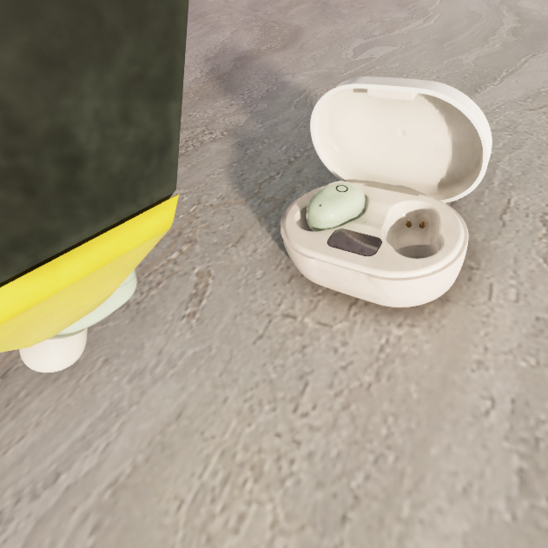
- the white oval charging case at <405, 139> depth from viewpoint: 13 centimetres.
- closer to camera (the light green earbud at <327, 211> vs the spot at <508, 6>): The light green earbud at <327, 211>.
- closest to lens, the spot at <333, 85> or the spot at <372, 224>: The spot at <372, 224>.
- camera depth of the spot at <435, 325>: 12 centimetres.
